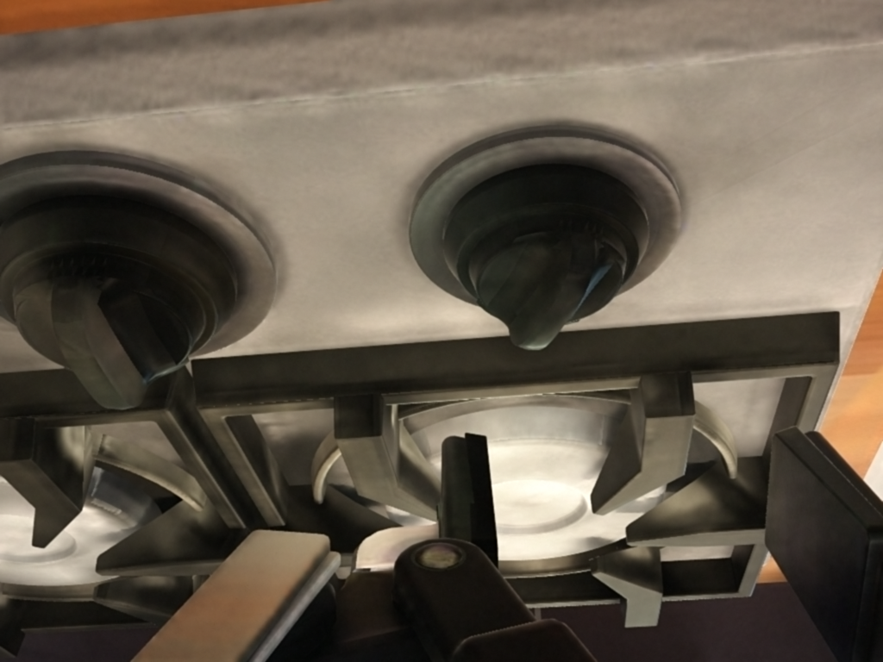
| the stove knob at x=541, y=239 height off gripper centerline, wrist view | up: 3.8 cm |
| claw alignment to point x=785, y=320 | right: 4.1 cm, then up: 1.3 cm |
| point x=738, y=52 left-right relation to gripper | right |
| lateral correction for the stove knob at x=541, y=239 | left: 1.4 cm |
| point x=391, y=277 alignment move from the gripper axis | left: 4.0 cm, then up: 2.4 cm |
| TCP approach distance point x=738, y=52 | 0.6 cm |
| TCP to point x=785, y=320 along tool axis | 4.5 cm |
